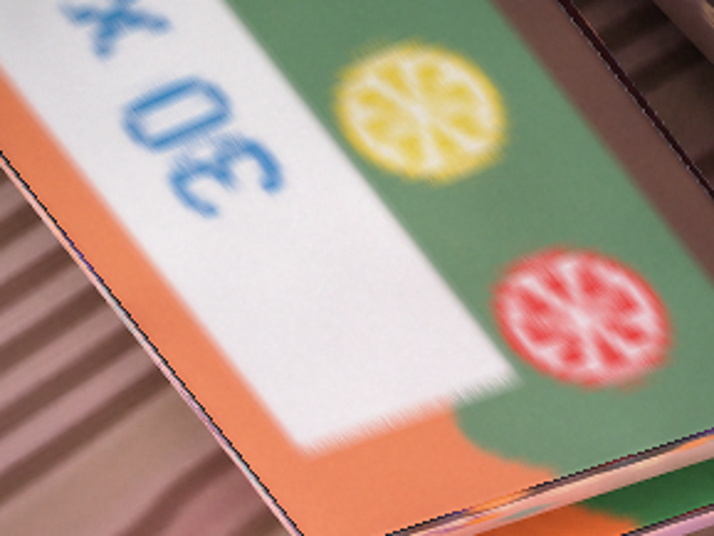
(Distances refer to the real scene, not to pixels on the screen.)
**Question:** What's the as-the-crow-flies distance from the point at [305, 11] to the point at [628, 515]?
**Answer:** 0.097 m

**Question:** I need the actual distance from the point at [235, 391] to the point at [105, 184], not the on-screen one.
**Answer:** 0.040 m

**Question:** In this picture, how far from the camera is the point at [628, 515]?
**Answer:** 0.468 m

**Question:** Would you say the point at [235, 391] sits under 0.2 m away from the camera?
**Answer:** nope

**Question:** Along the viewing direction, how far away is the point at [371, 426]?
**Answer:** 0.443 m

